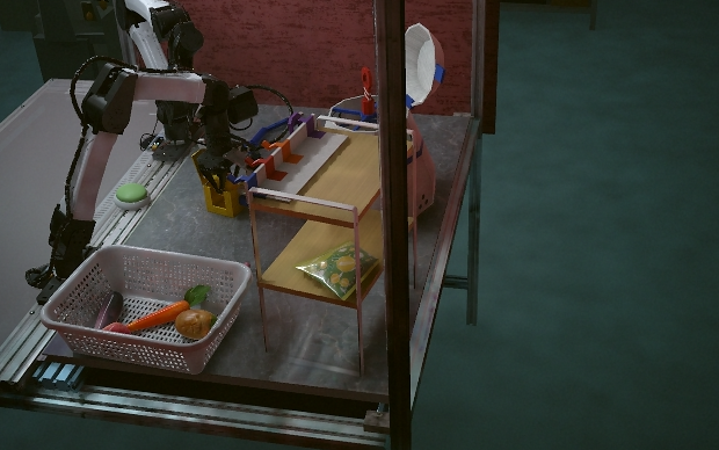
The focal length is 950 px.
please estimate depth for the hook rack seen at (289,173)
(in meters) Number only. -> 1.71
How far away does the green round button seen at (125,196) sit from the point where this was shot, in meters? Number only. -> 2.26
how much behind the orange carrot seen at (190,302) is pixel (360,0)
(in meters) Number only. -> 0.62
